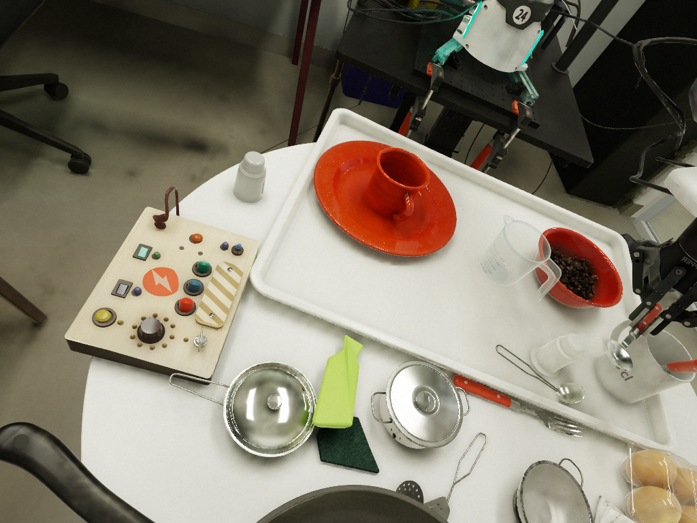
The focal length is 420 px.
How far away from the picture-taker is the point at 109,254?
4.256 feet

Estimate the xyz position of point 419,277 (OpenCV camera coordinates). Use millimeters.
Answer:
(110, 25, 656)

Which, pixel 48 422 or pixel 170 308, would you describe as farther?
pixel 48 422

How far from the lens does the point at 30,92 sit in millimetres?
1560

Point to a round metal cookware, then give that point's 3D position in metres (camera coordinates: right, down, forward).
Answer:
(267, 426), at (-0.082, 0.169, 0.432)

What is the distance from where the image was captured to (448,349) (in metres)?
0.596

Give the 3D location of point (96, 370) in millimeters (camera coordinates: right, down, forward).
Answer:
(-263, 114, 441)

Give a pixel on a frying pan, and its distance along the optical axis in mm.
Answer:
(24, 448), 315 mm

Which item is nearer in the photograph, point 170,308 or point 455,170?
point 170,308

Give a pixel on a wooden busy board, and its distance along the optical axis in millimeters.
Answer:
(133, 315), 457 millimeters

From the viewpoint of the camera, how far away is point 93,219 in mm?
1346

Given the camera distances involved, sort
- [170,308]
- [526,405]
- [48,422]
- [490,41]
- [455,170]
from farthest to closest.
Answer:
[48,422]
[490,41]
[455,170]
[526,405]
[170,308]

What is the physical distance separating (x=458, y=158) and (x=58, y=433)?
200.7 centimetres

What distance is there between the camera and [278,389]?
45.7 cm

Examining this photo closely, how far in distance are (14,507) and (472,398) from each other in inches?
39.31

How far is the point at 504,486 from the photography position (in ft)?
1.681

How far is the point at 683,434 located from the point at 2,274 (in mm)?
1571

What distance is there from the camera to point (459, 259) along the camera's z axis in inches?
27.90

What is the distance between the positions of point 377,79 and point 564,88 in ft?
3.930

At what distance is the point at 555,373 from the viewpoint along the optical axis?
627mm
